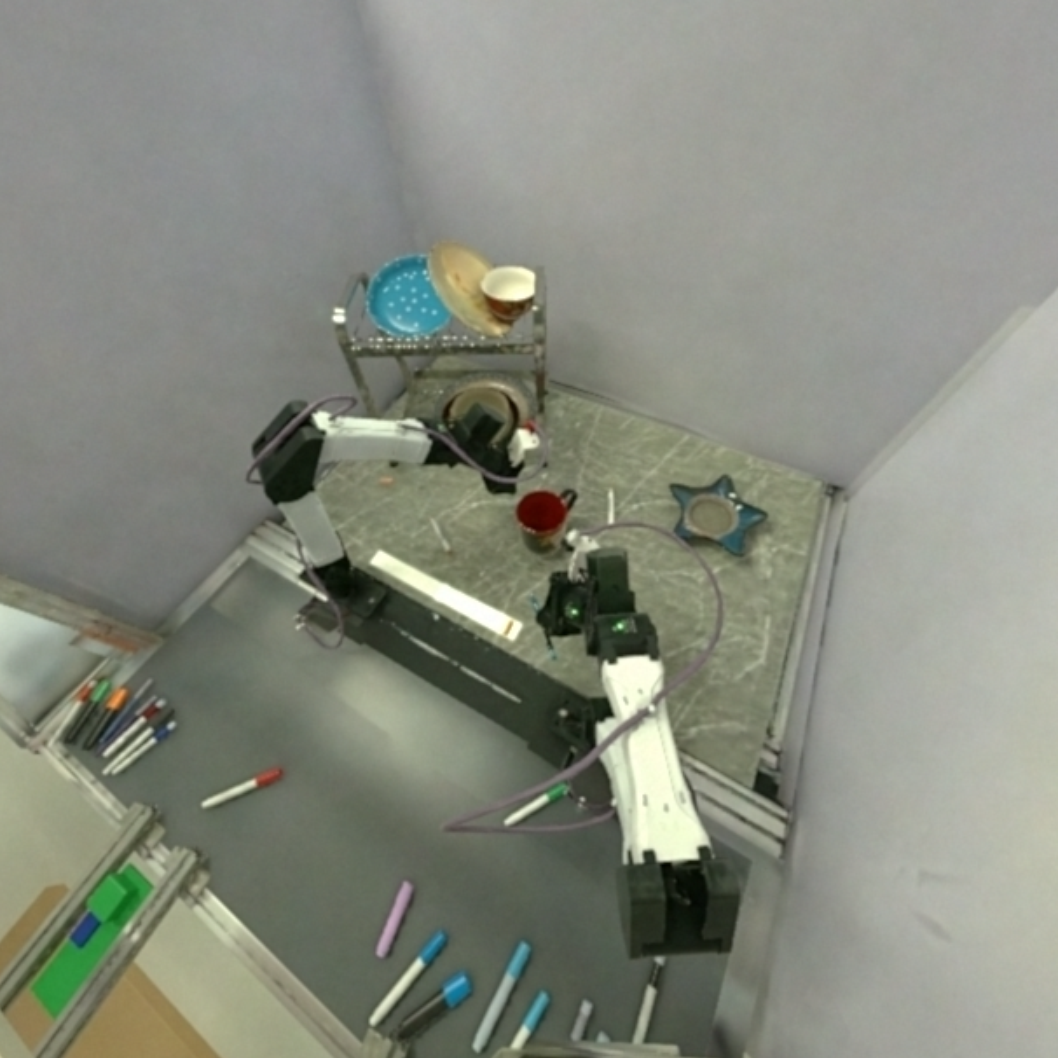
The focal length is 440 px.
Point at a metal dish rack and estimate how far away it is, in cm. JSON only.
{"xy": [346, 348], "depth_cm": 84.2}
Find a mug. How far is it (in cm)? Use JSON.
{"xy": [547, 512], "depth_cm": 98.6}
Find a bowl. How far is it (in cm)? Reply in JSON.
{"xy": [505, 290], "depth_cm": 92.6}
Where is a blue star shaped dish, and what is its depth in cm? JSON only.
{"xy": [700, 505], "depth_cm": 102.2}
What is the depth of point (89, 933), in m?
0.658
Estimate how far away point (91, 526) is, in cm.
75.2
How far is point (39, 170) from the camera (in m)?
0.554
